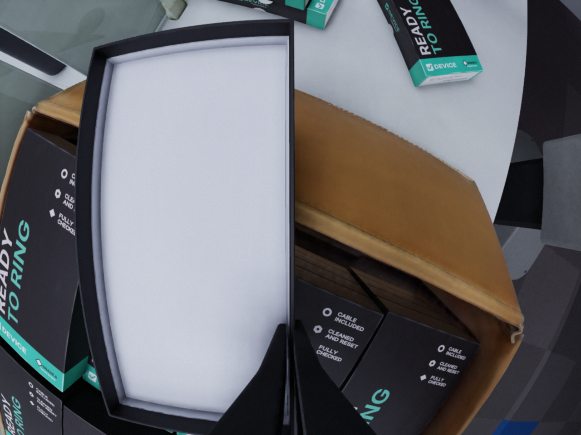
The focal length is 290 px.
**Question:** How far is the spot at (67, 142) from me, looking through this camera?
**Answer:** 19.0 centimeters

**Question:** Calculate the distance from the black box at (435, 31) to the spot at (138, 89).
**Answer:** 39.1 centimeters

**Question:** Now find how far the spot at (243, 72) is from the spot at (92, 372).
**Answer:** 28.5 centimeters

